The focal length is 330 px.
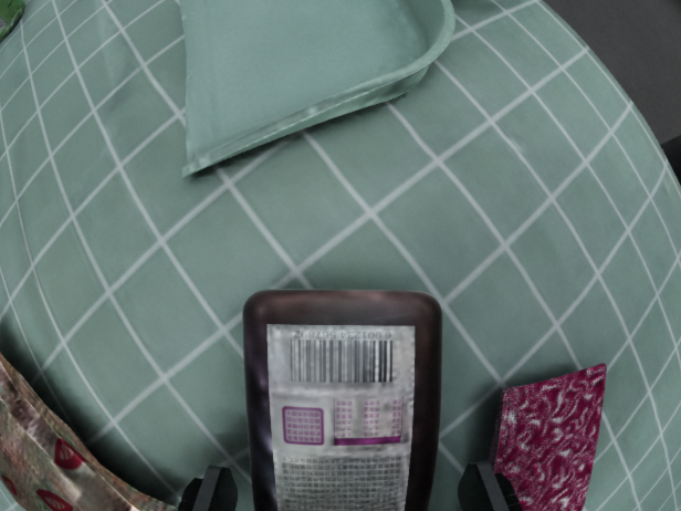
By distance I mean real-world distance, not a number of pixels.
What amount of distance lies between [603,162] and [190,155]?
0.214 metres

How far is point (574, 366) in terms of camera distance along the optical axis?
5.07 inches

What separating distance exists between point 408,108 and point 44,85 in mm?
234

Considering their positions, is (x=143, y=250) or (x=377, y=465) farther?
(x=143, y=250)

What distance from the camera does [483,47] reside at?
5.64 inches

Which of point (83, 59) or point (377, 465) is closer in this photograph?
point (377, 465)

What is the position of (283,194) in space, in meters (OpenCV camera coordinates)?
(-0.023, -0.025, 0.133)

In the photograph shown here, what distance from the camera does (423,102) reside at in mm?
139

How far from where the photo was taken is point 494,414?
0.127 metres

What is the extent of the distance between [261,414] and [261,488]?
0.092 feet

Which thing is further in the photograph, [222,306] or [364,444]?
[222,306]

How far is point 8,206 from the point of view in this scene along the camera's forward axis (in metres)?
0.129

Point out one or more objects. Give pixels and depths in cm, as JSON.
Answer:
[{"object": "dark brown bottle", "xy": [367, 375], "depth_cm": 8.5}]

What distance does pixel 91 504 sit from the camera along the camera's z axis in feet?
0.290

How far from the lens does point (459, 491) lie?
3.89 inches

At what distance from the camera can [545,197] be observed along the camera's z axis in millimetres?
136

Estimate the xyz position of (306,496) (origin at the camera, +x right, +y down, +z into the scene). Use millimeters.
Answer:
(-10, 74, 83)
